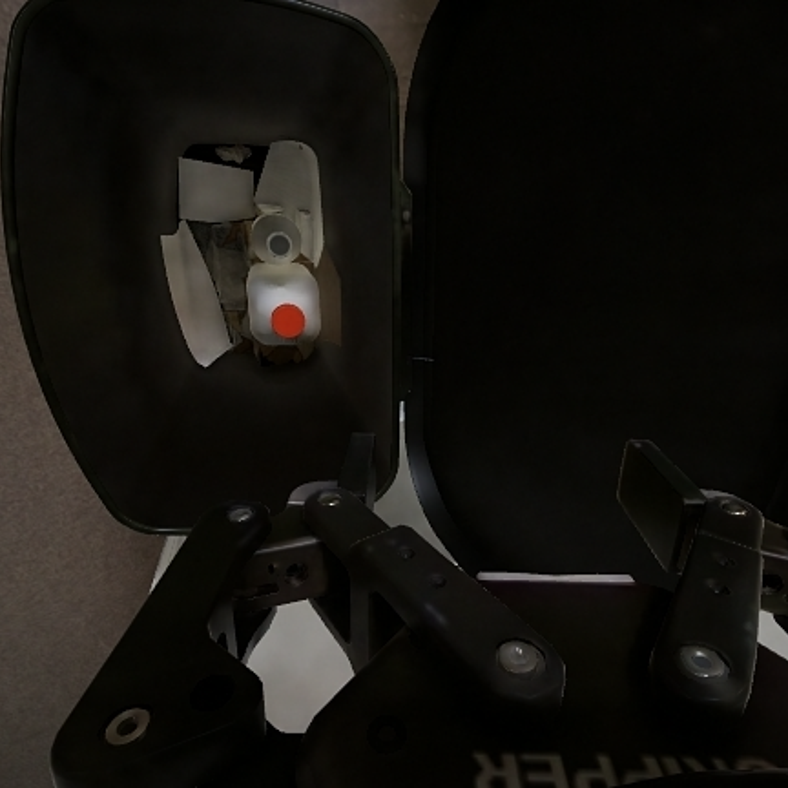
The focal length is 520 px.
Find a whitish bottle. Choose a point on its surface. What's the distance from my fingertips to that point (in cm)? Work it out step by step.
Where the fingertips would meet: at (494, 451), depth ≈ 17.1 cm
Whitish bottle: at (272, 241), depth ≈ 58.0 cm
Ahead = object depth - fingertip depth = 58.0 - 17.1 = 40.9 cm
Right of the fingertips ≈ -19.1 cm
Down from the fingertips ≈ -19.0 cm
Straight-line distance = √(ahead² + right² + down²) = √(40.9² + (-19.1)² + (-19.0)²) = 49.0 cm
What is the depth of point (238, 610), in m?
0.110
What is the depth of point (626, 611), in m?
0.089
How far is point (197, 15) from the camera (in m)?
0.351
